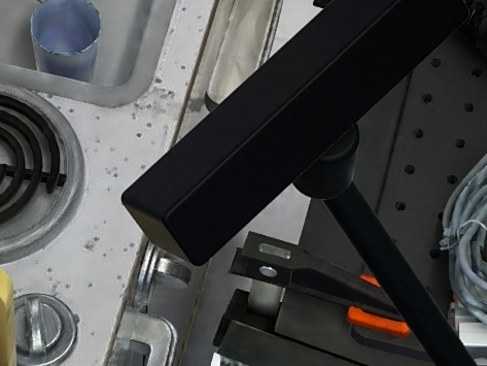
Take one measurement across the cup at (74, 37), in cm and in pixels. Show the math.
Actual size ≈ 4.9 cm
Edge pixels: (30, 32), (99, 41)
Size in pixels = √((99 − 30)² + (41 − 32)²) = 70 px
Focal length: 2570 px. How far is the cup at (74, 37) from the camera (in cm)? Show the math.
Depth = focal length × actual size / size in pixels = 2570 × 4.9 / 70 = 179.9 cm
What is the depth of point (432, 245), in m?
1.471
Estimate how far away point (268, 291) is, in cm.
146.8
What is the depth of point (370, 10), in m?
1.054
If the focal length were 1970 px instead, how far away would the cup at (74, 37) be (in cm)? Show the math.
Depth = focal length × actual size / size in pixels = 1970 × 4.9 / 70 = 137.9 cm
